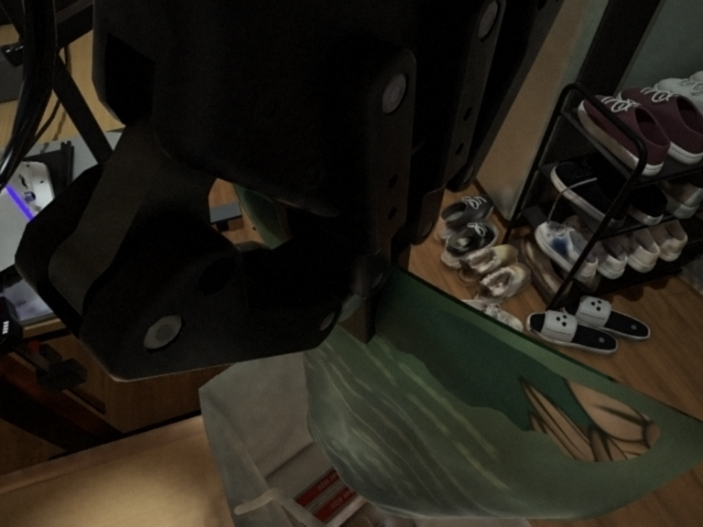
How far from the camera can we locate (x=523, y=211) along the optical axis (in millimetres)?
1497

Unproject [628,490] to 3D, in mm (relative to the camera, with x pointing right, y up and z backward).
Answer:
(73, -60, -121)

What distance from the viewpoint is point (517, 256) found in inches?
62.88

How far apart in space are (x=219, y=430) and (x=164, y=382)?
122.6 centimetres

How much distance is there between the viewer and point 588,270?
50.76 inches

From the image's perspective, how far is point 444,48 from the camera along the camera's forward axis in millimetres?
77

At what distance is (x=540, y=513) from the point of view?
147 millimetres

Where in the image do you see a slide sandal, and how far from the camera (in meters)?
[550,321], 1.407 meters

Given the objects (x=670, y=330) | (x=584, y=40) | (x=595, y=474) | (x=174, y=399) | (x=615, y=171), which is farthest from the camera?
(x=670, y=330)

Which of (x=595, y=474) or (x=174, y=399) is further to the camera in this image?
(x=174, y=399)

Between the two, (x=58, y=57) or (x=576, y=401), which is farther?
(x=58, y=57)

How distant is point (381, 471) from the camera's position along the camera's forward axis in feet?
0.686

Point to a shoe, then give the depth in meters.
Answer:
[570,179], 1.240 meters

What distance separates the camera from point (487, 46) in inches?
3.16

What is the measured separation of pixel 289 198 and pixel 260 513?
275mm

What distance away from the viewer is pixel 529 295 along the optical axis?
1551 mm

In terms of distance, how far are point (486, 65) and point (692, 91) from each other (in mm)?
1343

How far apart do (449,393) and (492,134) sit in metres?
0.078

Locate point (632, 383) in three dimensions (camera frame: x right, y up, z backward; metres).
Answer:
(0.833, -0.358, -1.360)
